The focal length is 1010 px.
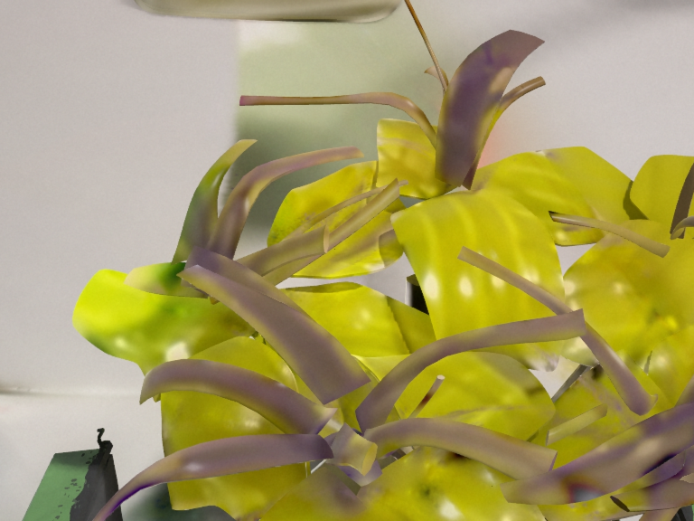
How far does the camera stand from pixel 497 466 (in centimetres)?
7.5

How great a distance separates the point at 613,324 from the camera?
114 mm

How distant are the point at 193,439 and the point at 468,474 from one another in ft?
0.092

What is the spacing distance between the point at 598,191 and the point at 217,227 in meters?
0.055

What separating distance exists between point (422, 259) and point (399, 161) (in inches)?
0.75

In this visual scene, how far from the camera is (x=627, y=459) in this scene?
7.5 centimetres

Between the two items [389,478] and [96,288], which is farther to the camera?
[96,288]

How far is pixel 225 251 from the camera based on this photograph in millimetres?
99

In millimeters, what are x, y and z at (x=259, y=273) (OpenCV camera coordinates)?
(-8, 1, 94)

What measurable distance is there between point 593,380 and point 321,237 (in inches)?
1.53

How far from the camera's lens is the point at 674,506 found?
0.073m

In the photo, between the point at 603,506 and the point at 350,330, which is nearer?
the point at 603,506

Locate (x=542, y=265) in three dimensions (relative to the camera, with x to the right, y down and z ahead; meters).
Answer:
(0.023, 0.001, 0.116)

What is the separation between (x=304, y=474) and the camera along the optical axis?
9.4 centimetres

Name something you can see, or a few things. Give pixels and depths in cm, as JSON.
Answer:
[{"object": "artificial yellow flowers", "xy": [346, 369], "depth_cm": 8.1}]

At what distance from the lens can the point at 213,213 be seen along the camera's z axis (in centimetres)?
10.0

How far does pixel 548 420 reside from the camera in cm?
10.1
